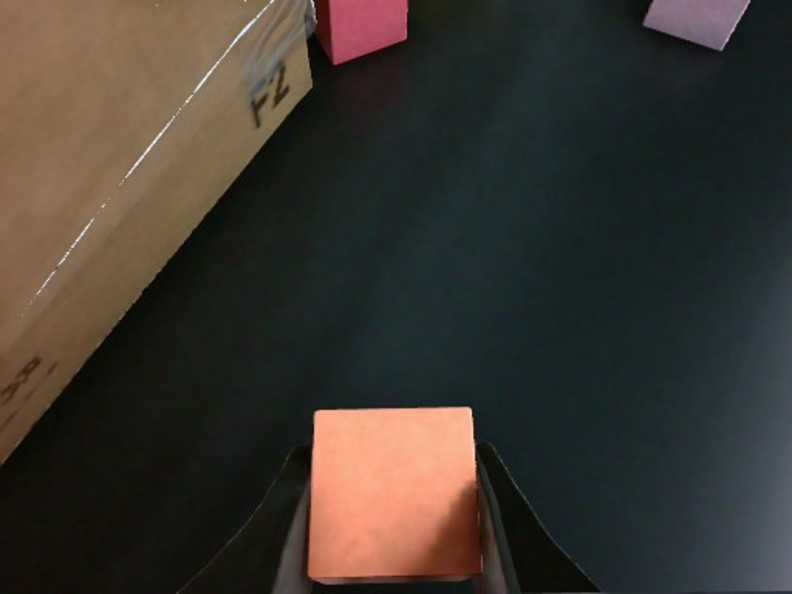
1. Edge to edge, how wide is the orange cube seen at column 402, row 481? Roughly is fine.
0.04 m.
2. From this vantage point, how far off is the orange cube seen at column 402, row 481? Roughly is fine.
0.13 m.
